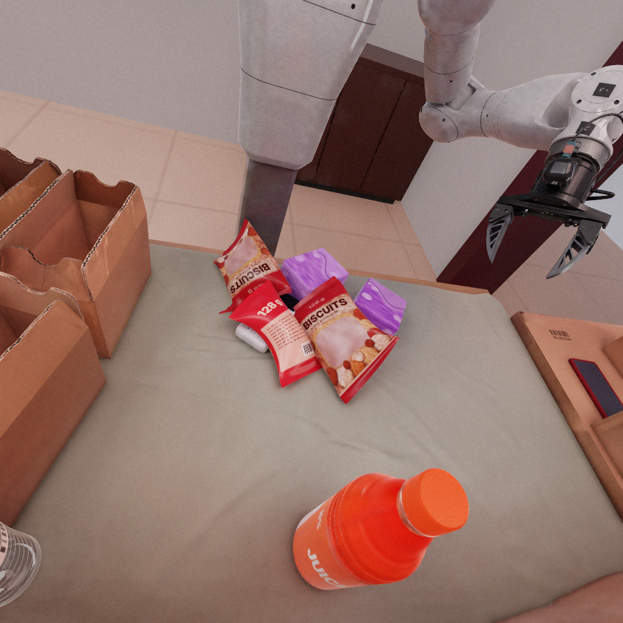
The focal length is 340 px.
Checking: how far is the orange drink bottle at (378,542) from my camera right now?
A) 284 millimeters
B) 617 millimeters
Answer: A)
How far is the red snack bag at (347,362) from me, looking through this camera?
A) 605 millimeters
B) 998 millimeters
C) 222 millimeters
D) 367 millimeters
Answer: A)
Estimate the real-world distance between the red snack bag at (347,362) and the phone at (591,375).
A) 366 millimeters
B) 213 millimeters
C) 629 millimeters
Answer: C)
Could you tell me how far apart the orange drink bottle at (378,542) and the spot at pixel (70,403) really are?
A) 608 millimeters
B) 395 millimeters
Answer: B)
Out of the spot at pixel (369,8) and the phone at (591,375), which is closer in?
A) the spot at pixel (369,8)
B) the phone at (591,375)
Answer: A)
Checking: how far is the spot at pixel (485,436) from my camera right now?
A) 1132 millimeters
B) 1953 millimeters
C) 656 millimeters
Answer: C)
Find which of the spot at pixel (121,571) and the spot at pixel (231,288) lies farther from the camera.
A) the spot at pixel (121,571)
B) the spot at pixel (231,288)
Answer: B)
